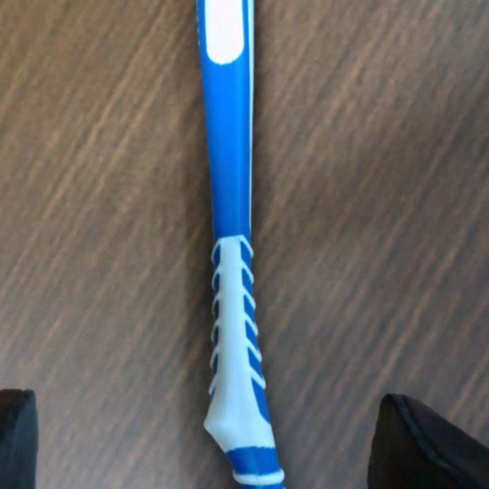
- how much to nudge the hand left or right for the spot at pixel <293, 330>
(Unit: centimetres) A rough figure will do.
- right 2 cm
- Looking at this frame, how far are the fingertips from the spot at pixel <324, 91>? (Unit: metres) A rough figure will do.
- around 0.08 m
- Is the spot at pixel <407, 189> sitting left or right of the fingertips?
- right
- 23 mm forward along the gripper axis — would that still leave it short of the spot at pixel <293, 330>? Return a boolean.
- true
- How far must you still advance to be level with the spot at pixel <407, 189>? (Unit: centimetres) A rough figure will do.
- around 6 cm
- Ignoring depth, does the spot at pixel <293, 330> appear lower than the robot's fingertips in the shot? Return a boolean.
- false
